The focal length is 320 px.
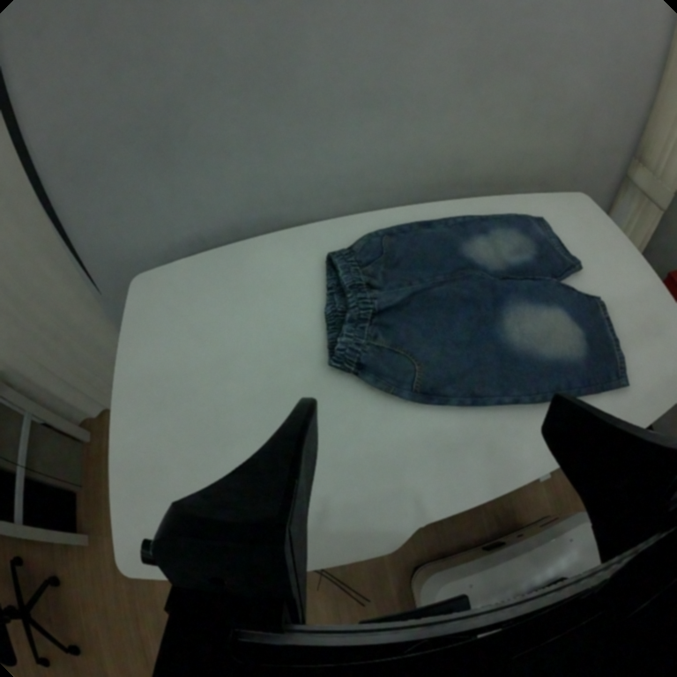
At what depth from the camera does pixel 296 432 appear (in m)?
0.08

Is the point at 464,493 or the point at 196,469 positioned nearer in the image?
the point at 464,493

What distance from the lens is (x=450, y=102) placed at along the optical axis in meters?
0.51

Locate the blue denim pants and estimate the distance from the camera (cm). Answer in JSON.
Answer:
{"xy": [466, 292], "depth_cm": 48.0}

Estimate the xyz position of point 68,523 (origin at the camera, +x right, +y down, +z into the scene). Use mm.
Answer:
(-1191, 814, 902)

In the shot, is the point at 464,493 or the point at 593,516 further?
the point at 464,493

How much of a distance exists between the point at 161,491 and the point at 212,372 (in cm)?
20.0

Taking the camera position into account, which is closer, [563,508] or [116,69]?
[116,69]

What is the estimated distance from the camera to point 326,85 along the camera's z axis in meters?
0.44

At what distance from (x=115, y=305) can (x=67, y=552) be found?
1272 millimetres

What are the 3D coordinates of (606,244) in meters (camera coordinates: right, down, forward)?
(0.645, -0.225, 0.565)

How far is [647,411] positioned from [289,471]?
62.3 cm

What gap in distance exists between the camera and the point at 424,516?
34.5cm

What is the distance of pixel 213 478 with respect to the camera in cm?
38.9

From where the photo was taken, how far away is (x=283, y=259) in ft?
1.93

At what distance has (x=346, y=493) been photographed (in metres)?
0.37

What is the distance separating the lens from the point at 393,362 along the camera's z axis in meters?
0.44

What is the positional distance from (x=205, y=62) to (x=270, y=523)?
585mm
